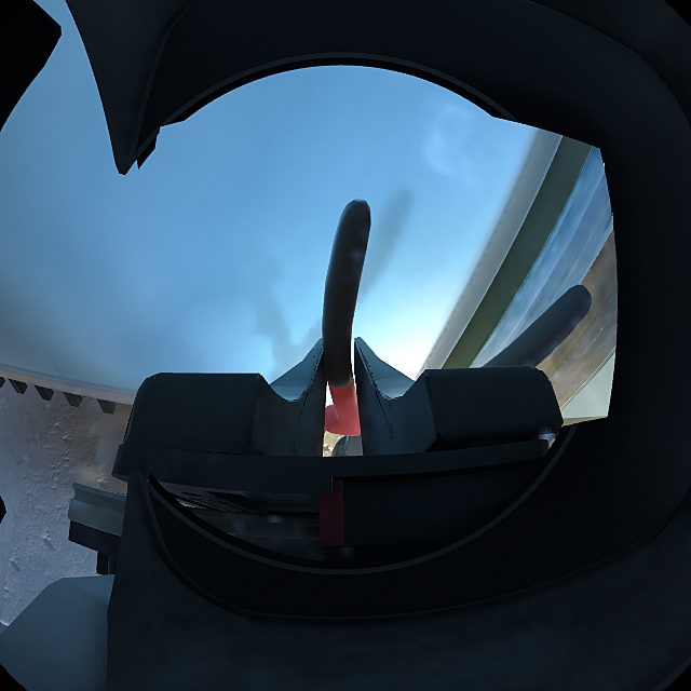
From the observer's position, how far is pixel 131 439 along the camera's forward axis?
0.036m

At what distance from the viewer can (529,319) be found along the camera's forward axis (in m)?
0.210

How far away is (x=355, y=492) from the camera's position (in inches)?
1.33

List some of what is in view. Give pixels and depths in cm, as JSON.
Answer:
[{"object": "red handled pliers", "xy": [347, 246], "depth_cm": 9.2}]

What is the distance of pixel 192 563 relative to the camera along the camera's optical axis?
14 mm

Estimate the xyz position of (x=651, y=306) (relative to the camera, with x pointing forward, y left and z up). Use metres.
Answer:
(0.013, -0.017, 0.002)

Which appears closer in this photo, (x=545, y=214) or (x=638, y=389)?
(x=638, y=389)

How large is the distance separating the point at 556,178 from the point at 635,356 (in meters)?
0.209

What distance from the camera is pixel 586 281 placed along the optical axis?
0.217 meters

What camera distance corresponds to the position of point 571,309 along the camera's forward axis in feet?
0.363

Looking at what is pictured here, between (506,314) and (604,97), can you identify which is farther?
(506,314)

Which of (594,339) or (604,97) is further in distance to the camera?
(594,339)

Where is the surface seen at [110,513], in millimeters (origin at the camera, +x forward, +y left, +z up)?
(34, 34, -25)

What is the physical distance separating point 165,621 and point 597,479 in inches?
0.98

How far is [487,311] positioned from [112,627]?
0.810 ft

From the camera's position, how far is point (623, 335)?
1.3 centimetres

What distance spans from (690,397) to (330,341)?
0.369 feet

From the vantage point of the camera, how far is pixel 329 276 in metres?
0.102
